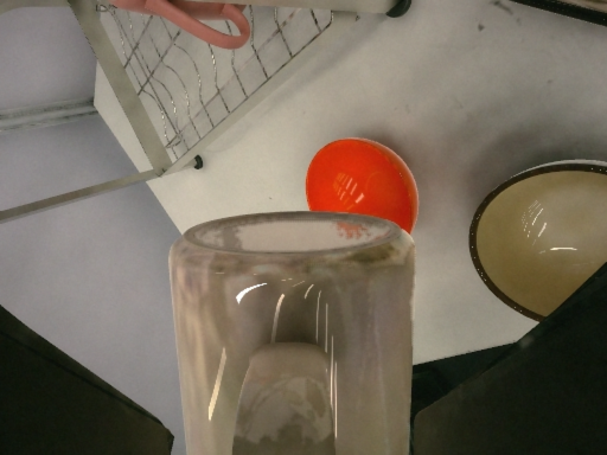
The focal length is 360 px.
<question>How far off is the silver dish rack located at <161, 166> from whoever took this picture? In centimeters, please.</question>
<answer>Roughly 52 cm from the viewpoint.</answer>
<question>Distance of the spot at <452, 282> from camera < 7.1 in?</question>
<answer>no</answer>
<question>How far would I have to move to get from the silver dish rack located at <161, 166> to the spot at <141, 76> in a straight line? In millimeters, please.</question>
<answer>Approximately 181 mm.</answer>
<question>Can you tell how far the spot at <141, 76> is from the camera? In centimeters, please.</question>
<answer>The spot at <141, 76> sits about 59 cm away.</answer>
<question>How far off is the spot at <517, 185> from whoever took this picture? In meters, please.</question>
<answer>0.25 m or so.</answer>
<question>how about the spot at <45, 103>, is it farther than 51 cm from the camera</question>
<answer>yes</answer>
